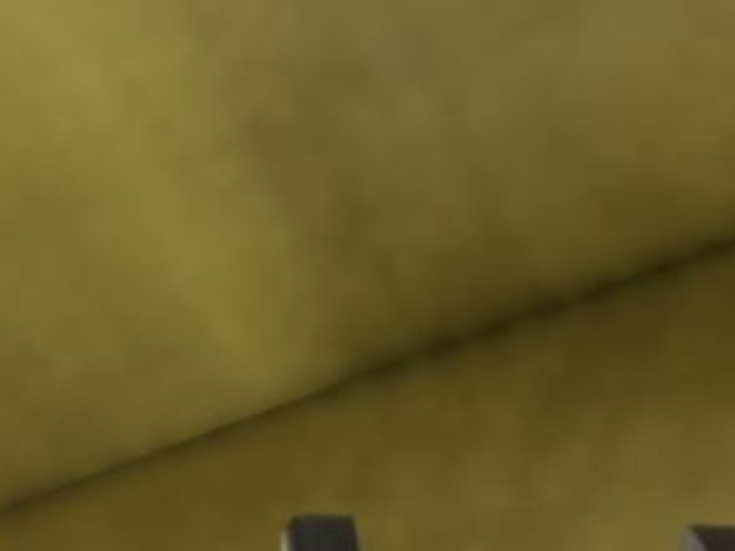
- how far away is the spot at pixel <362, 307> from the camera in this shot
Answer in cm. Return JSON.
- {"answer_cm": 50.2}
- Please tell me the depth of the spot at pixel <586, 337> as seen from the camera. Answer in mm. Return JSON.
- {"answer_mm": 475}
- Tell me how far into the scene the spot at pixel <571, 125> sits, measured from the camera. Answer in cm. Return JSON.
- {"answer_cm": 47.3}
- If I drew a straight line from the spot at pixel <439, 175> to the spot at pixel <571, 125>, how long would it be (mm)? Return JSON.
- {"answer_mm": 41}
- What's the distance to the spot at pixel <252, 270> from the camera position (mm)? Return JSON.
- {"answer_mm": 497}
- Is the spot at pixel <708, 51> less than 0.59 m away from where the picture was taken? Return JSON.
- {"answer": true}
